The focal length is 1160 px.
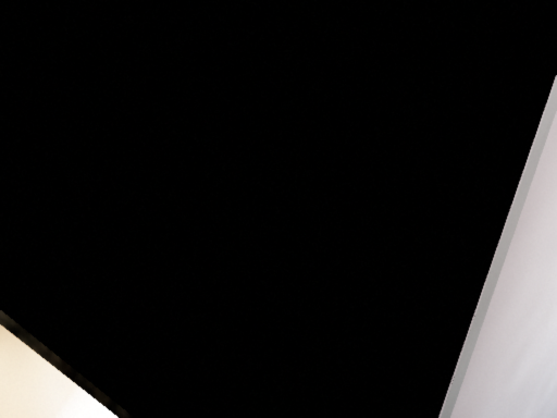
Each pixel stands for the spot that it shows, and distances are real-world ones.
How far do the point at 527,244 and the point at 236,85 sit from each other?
67.1 cm

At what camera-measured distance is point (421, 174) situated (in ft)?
7.108

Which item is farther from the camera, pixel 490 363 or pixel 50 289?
pixel 50 289

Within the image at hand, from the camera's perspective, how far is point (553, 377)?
10.060ft

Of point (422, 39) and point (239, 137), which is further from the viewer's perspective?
point (239, 137)

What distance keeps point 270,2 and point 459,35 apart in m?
0.429

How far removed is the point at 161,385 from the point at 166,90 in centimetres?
84.3

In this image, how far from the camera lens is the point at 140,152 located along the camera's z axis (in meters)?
2.690

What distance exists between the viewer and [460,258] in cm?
217.1

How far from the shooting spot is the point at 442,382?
2.318 meters

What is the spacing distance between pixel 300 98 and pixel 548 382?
1.217 metres

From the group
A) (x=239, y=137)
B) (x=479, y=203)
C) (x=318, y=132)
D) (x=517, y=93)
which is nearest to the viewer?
(x=517, y=93)

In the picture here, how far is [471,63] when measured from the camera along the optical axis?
78.82 inches

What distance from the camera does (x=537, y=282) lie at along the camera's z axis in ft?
8.072

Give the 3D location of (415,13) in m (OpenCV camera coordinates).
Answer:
(0.240, -0.343, 2.040)

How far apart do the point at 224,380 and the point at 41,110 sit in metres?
0.806

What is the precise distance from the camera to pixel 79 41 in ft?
8.807

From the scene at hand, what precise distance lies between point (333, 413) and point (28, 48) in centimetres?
114.2

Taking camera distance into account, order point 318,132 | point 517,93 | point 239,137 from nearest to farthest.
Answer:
point 517,93 < point 318,132 < point 239,137

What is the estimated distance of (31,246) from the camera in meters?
3.154

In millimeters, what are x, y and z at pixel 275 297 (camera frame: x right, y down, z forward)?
(-6, 196, 2569)

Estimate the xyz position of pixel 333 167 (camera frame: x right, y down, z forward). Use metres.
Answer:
(0.109, -0.083, 2.307)

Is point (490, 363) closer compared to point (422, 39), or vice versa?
point (422, 39)
